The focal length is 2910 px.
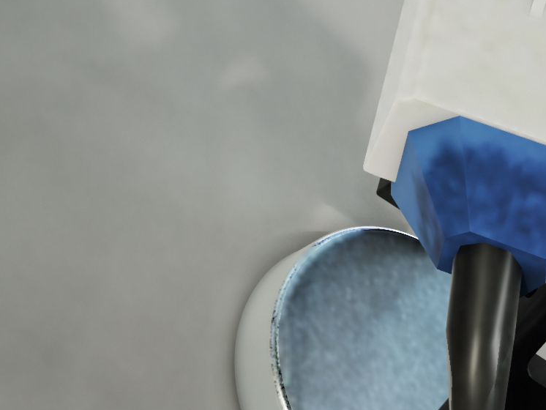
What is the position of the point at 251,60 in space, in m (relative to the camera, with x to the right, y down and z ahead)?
(-0.004, -0.030, 0.601)

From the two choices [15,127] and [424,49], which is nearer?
[424,49]

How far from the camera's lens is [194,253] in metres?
0.575

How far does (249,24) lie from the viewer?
605mm

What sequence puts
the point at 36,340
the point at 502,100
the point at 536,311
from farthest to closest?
1. the point at 36,340
2. the point at 536,311
3. the point at 502,100

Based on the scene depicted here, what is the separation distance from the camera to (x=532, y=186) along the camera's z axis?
0.372m

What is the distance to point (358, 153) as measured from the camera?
609mm

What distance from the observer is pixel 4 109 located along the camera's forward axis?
56.1cm

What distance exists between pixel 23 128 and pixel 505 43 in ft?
0.654

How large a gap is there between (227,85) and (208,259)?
0.132 feet

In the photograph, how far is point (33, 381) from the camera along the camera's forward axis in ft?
1.781

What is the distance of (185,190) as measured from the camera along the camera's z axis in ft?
1.901

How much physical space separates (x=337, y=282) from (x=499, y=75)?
202 millimetres

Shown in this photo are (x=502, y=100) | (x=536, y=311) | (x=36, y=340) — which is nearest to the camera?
(x=502, y=100)

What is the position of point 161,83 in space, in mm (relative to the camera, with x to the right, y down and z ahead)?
(-22, -24, 585)

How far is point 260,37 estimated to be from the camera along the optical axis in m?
0.605

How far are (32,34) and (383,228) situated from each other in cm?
8.1

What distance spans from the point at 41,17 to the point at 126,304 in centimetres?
6.0

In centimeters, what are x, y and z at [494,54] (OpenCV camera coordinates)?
(2.9, -2.0, 37.8)

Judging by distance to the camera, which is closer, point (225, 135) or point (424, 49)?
point (424, 49)

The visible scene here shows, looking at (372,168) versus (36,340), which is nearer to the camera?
(372,168)

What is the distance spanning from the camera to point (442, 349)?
0.585 metres
